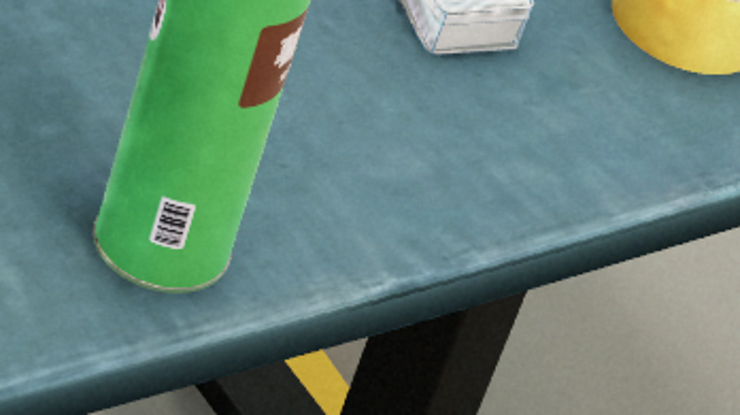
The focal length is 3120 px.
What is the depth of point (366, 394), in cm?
234.0
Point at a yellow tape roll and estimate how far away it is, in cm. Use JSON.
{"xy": [658, 1], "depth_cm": 169.5}
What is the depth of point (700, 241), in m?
2.84
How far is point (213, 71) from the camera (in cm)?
138.9
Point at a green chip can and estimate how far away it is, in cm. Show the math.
Location: (145, 228)
Edges: (133, 93), (267, 134)
Apparent span = √((267 − 133)² + (134 − 93)²) = 140 px
Actual span ≈ 6.4 cm
Depth = focal length × actual span / apparent span = 3120 × 6.4 / 140 = 142.6 cm
